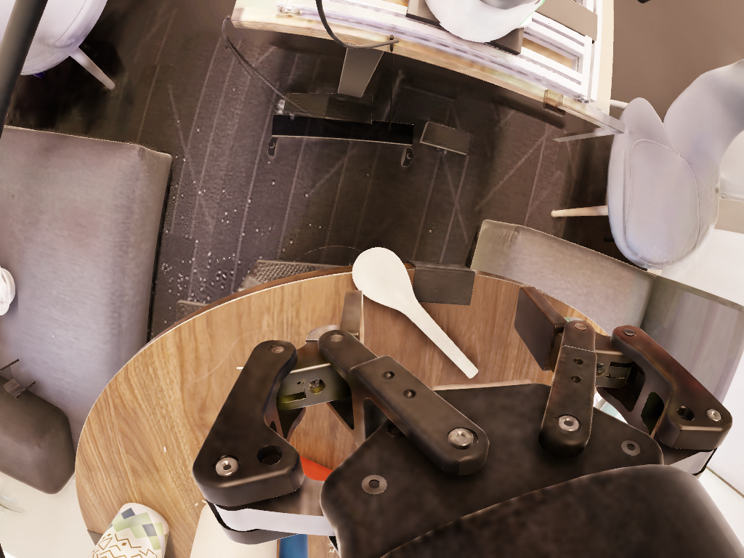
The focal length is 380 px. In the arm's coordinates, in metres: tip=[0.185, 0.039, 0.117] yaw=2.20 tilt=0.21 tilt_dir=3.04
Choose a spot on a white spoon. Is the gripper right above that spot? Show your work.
White spoon: pixel (389, 280)
Where the gripper would land: (394, 259)
Error right in the picture ≈ -0.003 m
Error up in the picture ≈ -0.016 m
Picture right, in the arm's axes = (cos(yaw), sin(yaw)) = (cos(2.20), sin(2.20)) = (-0.589, 0.808)
Picture up, in the arm's axes = (-sin(yaw), cos(yaw)) = (-0.808, -0.589)
Move = error right · picture right + error up · picture up = -0.003 · (-0.589, 0.808) + (-0.016) · (-0.808, -0.589) = (0.015, 0.007) m
Target = tip + move = (0.185, 0.039) + (0.015, 0.007) = (0.200, 0.046) m
Length of the move = √(0.015² + 0.007²) = 0.017 m
Lined up (within 0.02 m)? 0.017 < 0.02, so yes
